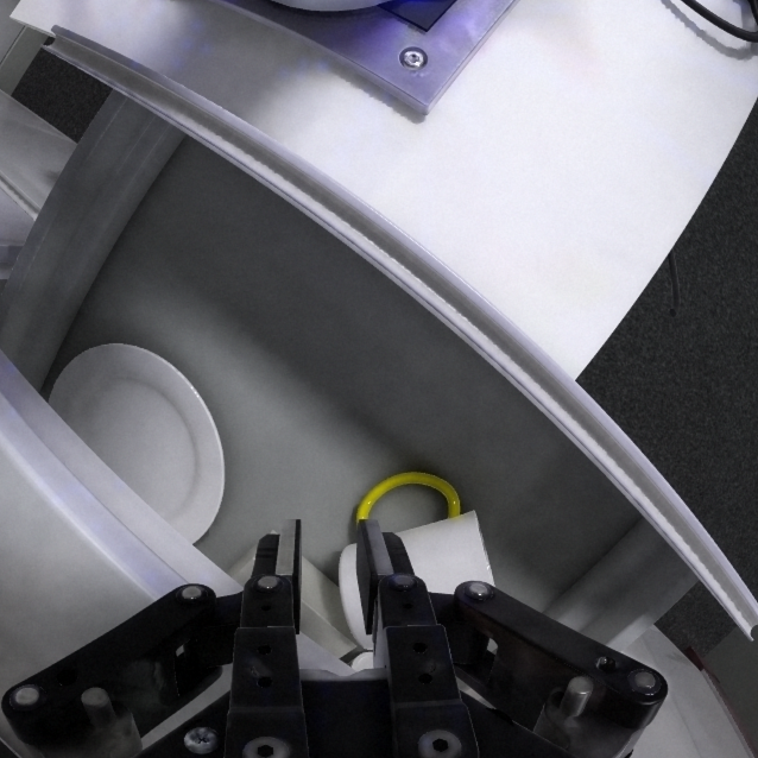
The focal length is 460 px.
pixel column 309, row 61 forward offset from the gripper tips along the gripper's axis (millimetres)	140
tool tip to pixel column 137, row 31 (millimetres)	379
finger alignment to pixel column 309, row 61 (millimetres; use signs: + is left and down)	(8, -247)
tool tip to pixel column 162, row 216 along axis (millimetres)	217
end effector centering move for pixel column 162, row 216 (millimetres; use signs: + is left and down)	(126, -158)
